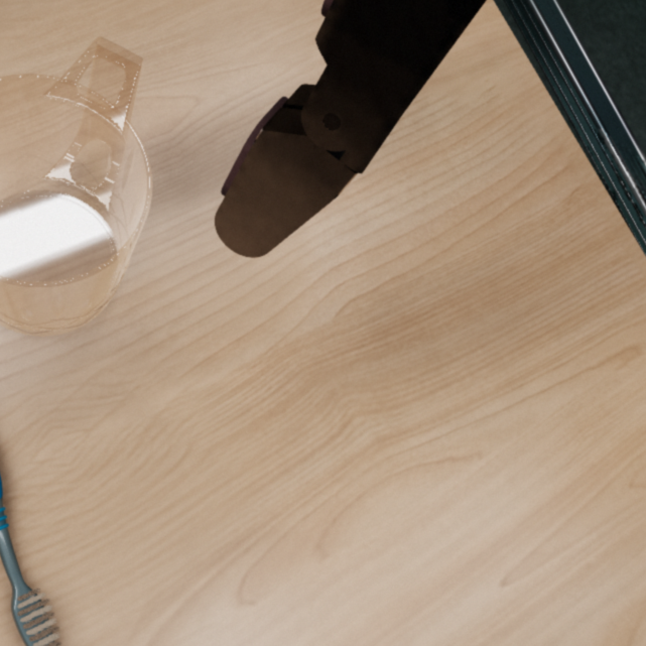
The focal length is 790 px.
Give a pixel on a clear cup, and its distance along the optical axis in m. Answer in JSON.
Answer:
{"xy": [17, 214], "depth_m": 0.352}

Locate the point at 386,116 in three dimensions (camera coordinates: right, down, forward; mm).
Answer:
(16, -53, 205)

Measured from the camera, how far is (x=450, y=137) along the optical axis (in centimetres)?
43.9

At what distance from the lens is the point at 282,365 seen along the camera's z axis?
1.247 feet

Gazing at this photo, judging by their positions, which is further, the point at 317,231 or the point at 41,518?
the point at 317,231

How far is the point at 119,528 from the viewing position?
341mm

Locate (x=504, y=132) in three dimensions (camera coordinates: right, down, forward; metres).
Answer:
(0.101, -0.107, 0.450)

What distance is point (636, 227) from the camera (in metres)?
1.244

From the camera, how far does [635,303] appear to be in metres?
0.452

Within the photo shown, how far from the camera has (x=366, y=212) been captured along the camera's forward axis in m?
0.412

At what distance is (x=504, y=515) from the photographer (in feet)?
1.311

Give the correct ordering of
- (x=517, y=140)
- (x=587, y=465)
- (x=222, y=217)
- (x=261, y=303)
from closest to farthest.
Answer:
(x=222, y=217) → (x=261, y=303) → (x=587, y=465) → (x=517, y=140)

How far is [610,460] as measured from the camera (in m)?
0.425

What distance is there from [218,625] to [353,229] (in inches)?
7.86

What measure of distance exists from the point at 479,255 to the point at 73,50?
23.2 cm

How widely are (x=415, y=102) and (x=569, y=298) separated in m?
0.136

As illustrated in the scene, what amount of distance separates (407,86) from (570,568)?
29.2 centimetres

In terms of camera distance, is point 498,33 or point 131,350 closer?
point 131,350
